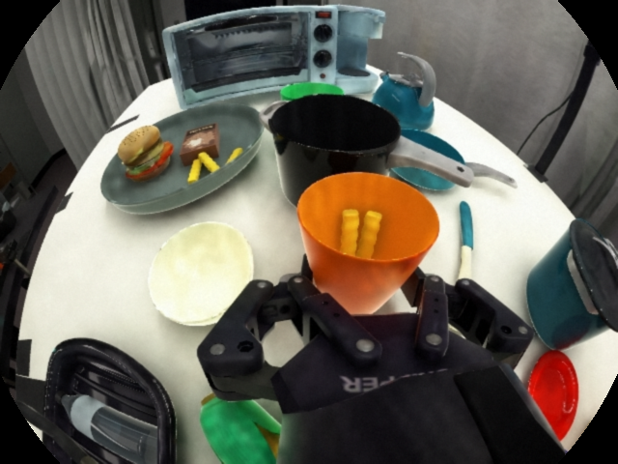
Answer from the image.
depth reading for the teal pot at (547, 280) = 13 centimetres
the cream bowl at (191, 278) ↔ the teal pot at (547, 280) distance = 32 centimetres
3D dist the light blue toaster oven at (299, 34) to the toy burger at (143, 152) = 34 centimetres
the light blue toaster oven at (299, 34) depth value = 32 centimetres
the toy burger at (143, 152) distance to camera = 24 centimetres
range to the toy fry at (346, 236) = 17 centimetres
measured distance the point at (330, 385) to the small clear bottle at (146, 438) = 13 centimetres
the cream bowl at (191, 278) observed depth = 18 centimetres
